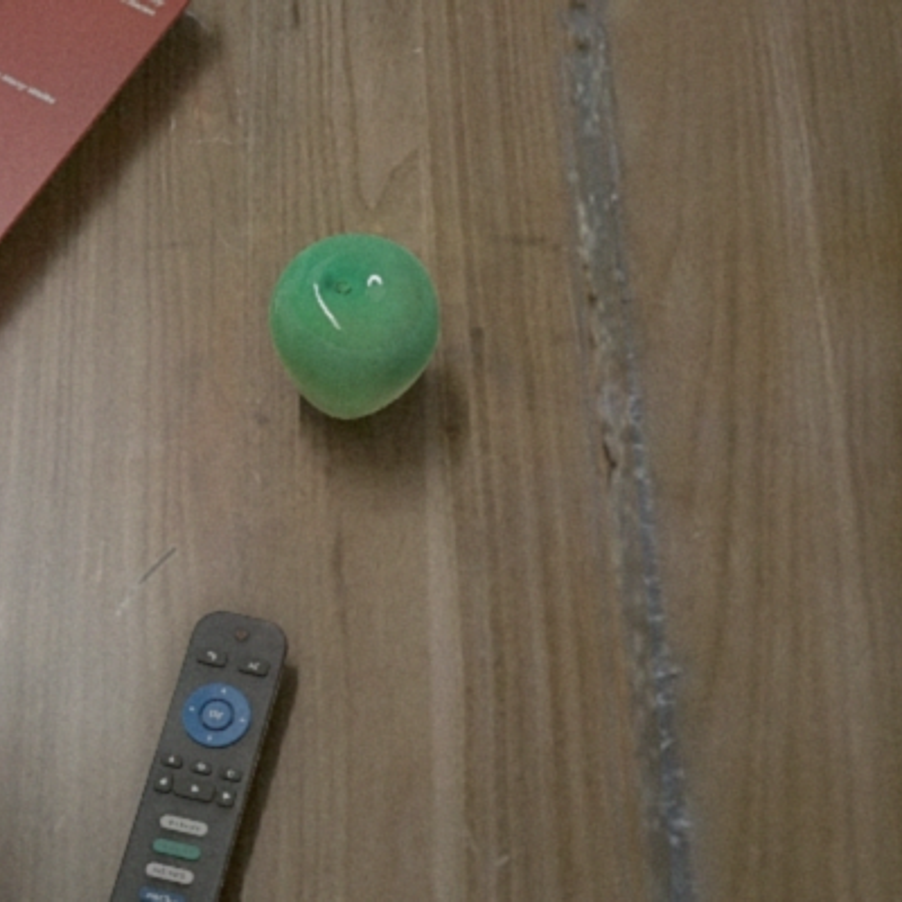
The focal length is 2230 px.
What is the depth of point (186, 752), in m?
0.85
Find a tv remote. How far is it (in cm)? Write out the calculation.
Pixel: (174, 860)
Edge pixels: (156, 750), (252, 780)
Size in the image = √((252 − 156)² + (780 − 750)²) = 101 px
Physical size ≈ 3.9 cm
Distance = focal length × physical size ÷ size in the image = 2230 × 3.9 ÷ 101 = 86.1 cm
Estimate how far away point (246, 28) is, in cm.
105.2
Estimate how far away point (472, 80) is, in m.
1.04
